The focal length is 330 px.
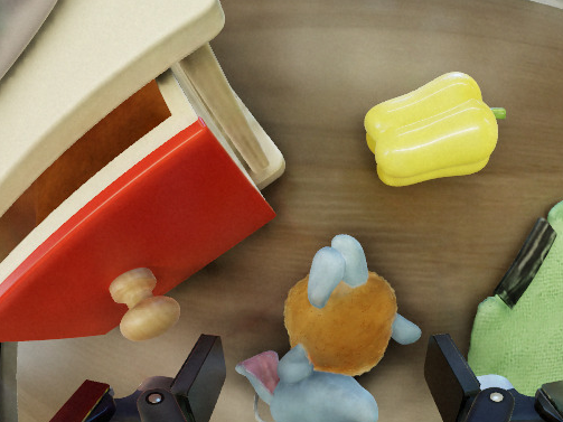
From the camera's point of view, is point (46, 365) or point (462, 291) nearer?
point (462, 291)

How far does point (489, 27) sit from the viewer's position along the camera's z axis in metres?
0.173

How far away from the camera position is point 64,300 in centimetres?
9.5

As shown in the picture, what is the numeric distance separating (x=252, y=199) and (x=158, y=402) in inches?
2.98

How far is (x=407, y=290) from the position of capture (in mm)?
144

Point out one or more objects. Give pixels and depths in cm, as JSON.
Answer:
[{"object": "plush toy", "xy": [316, 391], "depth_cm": 11.0}, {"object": "wooden box", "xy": [146, 207], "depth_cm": 8.2}, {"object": "yellow toy bell pepper", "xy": [462, 124], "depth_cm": 11.5}]

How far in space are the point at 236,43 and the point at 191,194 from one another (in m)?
0.153

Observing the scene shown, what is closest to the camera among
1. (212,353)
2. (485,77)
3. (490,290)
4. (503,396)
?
(503,396)

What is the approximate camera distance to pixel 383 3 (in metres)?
0.192

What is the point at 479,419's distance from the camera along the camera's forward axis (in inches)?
2.51

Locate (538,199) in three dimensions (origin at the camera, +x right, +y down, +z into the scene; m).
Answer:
(0.137, -0.002, 0.140)

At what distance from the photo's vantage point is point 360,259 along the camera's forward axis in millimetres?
121

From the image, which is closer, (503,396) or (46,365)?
(503,396)

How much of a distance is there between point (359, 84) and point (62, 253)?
168 mm

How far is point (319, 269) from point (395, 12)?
18.2 cm

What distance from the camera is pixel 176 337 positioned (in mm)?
157

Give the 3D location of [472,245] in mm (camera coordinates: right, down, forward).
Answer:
(92, 19, 143)

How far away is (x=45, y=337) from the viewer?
4.31 inches
